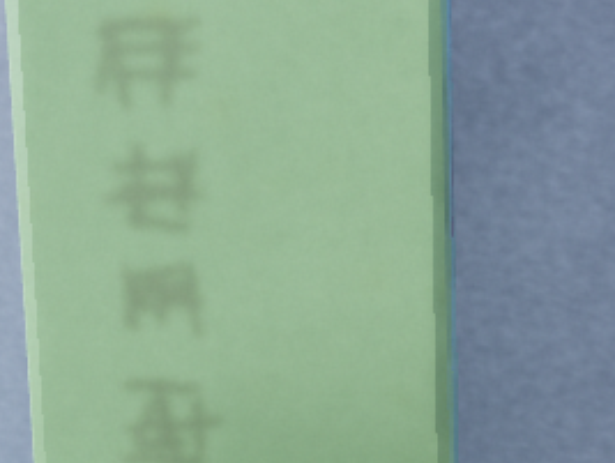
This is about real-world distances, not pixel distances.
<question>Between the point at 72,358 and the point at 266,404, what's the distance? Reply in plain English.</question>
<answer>It comes to 1.4 centimeters.</answer>
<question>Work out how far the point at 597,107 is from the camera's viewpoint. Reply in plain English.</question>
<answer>Around 26.9 centimeters.</answer>
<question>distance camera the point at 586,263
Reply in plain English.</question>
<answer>27.5 centimeters or so.</answer>
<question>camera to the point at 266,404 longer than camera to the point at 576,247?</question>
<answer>no</answer>
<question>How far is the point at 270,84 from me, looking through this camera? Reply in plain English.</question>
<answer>11.4 centimeters, roughly.</answer>
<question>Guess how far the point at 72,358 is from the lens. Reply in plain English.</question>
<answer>Roughly 12.0 centimeters from the viewpoint.</answer>
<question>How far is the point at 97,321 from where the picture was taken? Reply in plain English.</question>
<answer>11.9 centimeters or so.</answer>
